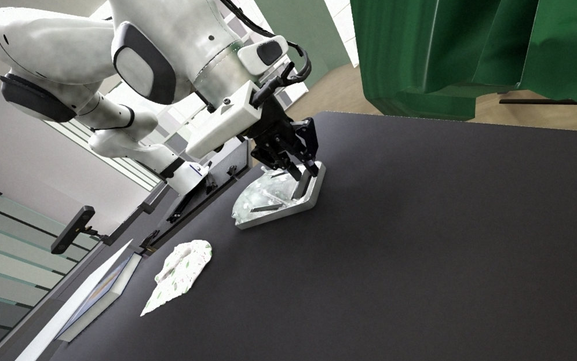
Query: Pixel column 189, row 200 and the blue book at column 93, row 301: which one is nearer to the camera?
Result: the blue book at column 93, row 301
Query: which is nearer, pixel column 212, row 354 or pixel column 246, row 203
Result: pixel column 212, row 354
Query: What's the camera's distance to the white cloth at column 181, row 264?
Result: roughly 18.4 inches
Query: Between pixel column 382, row 319 and pixel column 293, row 265, which is further from where the shot was taken?
Result: pixel column 293, row 265
Query: The blue book at column 93, row 301 to the white cloth at column 181, row 264, how far?
Result: roughly 18.9 inches
